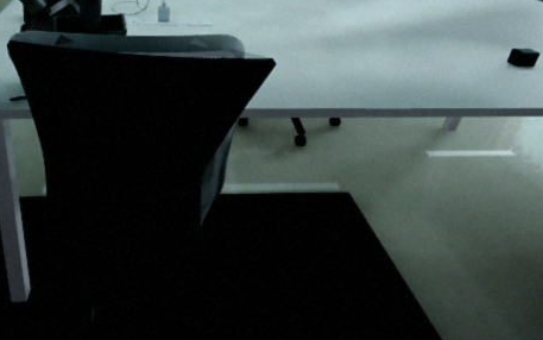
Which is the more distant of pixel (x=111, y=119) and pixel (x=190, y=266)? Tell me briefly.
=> Comparing how far pixel (x=111, y=119) and pixel (x=190, y=266) are from the camera, the farther is pixel (x=190, y=266).
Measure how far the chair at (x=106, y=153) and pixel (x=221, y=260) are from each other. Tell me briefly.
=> Pixel (x=221, y=260) lies at a distance from the chair at (x=106, y=153) of about 2.7 feet.
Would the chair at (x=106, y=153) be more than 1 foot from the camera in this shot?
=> yes
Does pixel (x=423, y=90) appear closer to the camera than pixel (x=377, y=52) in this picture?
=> yes
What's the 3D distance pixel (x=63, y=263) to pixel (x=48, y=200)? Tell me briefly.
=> The actual distance between pixel (x=63, y=263) and pixel (x=48, y=200) is close to 2.0 feet.
